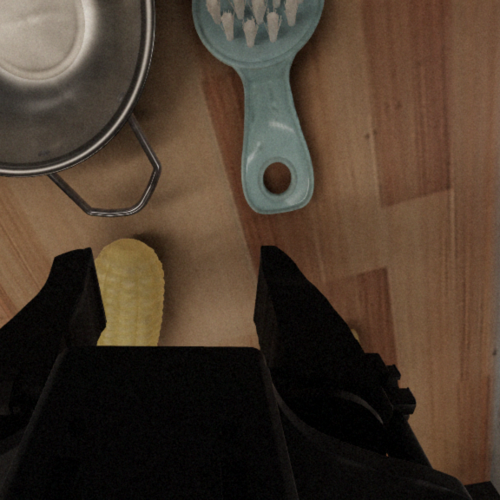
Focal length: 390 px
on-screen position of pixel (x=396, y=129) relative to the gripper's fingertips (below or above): above
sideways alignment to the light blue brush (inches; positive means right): +1.2
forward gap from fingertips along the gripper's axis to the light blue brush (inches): 1.5
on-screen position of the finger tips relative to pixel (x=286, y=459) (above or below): above
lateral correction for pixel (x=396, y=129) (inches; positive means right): +3.4
